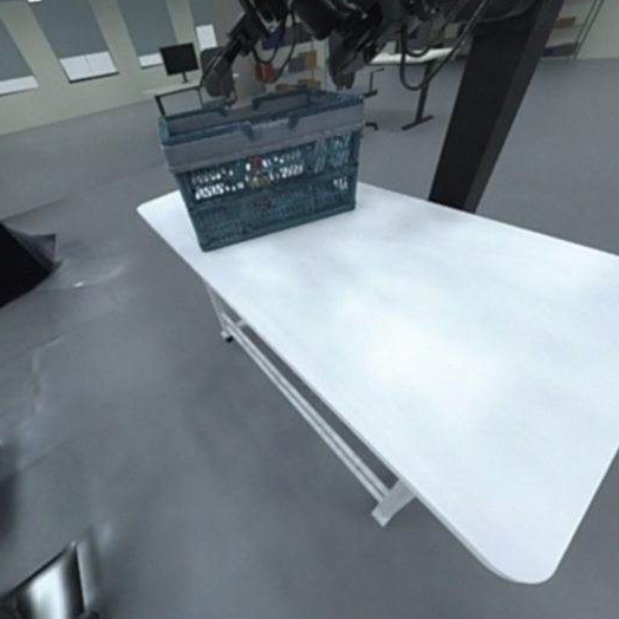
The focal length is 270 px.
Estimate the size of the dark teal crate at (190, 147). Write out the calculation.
Real size: about 42.6 cm
Opposite edges: (177, 185), (360, 149)
Size in the image = sqrt((360 - 177)^2 + (185 - 149)^2) = 187 px
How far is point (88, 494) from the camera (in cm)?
102.3
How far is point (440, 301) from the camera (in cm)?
46.9
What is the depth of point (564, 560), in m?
0.756
